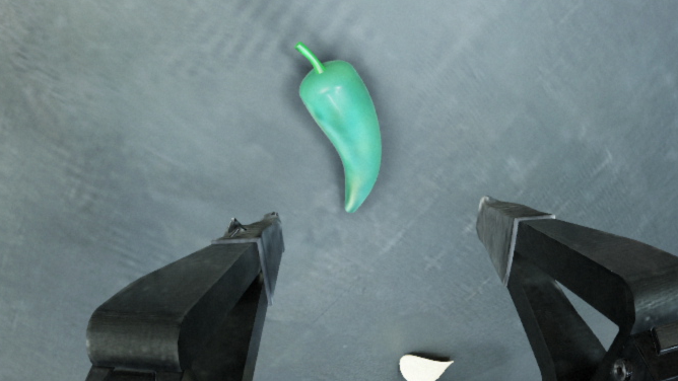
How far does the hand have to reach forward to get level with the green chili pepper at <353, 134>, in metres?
Looking down the gripper's axis, the fingertips are behind the green chili pepper at <353, 134> by 0.071 metres.
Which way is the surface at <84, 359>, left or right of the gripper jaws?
Measured against the claw, the surface at <84, 359> lies left.
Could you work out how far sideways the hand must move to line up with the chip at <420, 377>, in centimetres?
With respect to the gripper tips, the lateral displacement of the chip at <420, 377> is 6.2 centimetres to the right.
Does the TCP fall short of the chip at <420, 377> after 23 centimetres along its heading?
No.
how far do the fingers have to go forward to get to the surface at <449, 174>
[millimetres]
The approach depth from the fingertips to the surface at <449, 174> is about 106 millimetres.
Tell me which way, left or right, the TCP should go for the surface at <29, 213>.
Relative to my fingers, the surface at <29, 213> is on my left.
